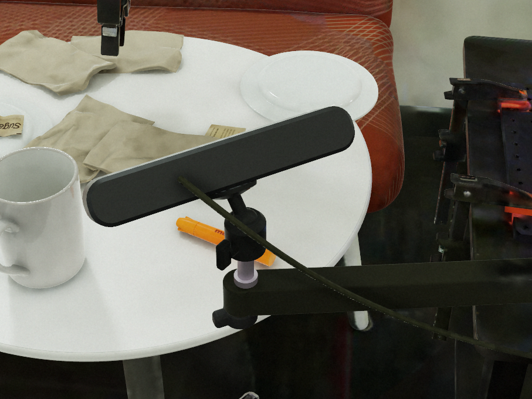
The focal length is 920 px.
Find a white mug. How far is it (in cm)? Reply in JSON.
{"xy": [46, 189], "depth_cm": 97.6}
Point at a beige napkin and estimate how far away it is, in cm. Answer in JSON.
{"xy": [37, 64], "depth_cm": 129.3}
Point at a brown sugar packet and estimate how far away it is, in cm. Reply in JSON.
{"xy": [12, 128], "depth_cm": 114.1}
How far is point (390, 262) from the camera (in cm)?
205.0
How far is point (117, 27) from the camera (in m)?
1.13
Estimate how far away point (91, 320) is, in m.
0.92
